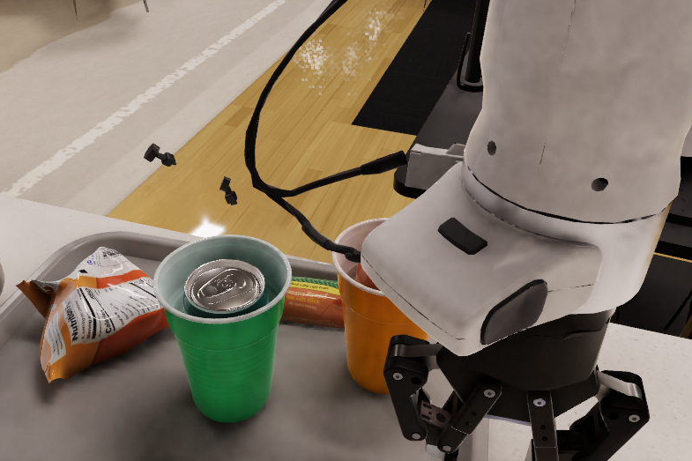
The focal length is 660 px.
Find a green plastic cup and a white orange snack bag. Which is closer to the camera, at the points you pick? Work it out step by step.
Green plastic cup: pixel (240, 354), depth ~ 44.1 cm
White orange snack bag: pixel (74, 315), depth ~ 50.0 cm
Compare the depths: 44.1 < 50.0
Answer: green plastic cup
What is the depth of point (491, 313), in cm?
23.8
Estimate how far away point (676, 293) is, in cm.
120.4
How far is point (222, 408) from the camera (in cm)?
47.5
